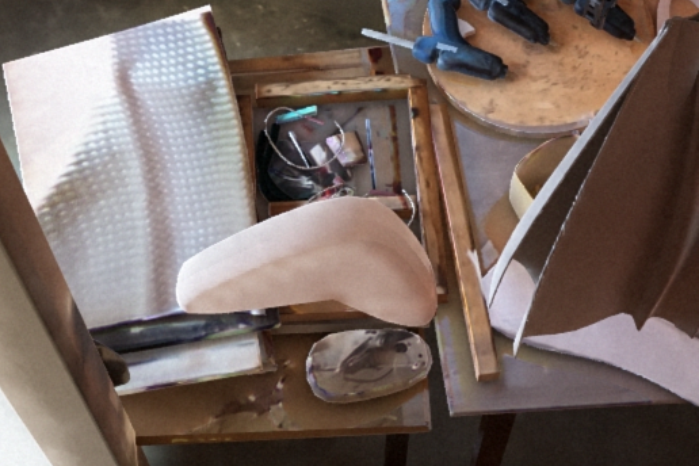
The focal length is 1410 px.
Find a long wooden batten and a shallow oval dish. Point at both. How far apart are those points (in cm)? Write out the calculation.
Long wooden batten: at (484, 359), depth ~ 204.6 cm
Shallow oval dish: at (329, 375), depth ~ 206.4 cm
Gap across the image ~ 22.4 cm
Depth gap = 206.4 - 204.6 = 1.8 cm
Distance = sqrt(gap across the image**2 + depth gap**2) = sqrt(22.4**2 + 1.8**2) = 22.5 cm
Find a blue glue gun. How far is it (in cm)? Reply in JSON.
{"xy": [500, 0], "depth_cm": 226.0}
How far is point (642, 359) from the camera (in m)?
2.046
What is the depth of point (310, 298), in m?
1.550
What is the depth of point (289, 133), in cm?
223.2
